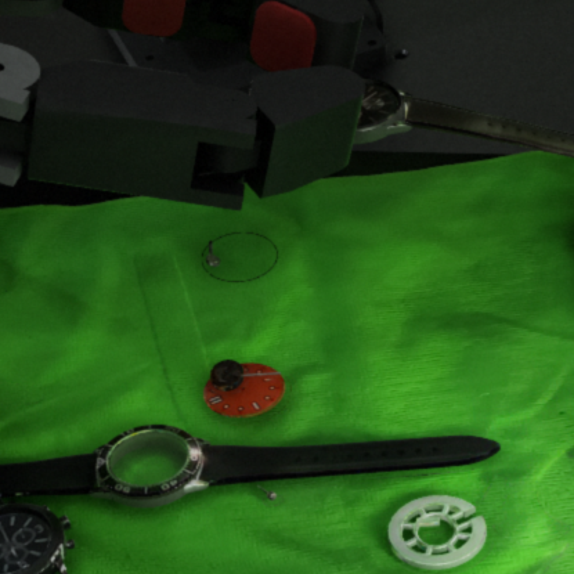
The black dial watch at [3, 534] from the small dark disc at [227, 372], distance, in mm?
124 mm

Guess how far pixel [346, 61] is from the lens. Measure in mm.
971 mm

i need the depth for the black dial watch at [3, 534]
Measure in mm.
846 mm

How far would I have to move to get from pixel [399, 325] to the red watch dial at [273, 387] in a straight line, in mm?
66 mm

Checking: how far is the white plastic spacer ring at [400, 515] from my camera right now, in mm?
842 mm

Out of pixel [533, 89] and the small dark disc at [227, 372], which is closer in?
the small dark disc at [227, 372]

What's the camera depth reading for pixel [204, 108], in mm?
885 mm

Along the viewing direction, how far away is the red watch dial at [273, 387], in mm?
910 mm

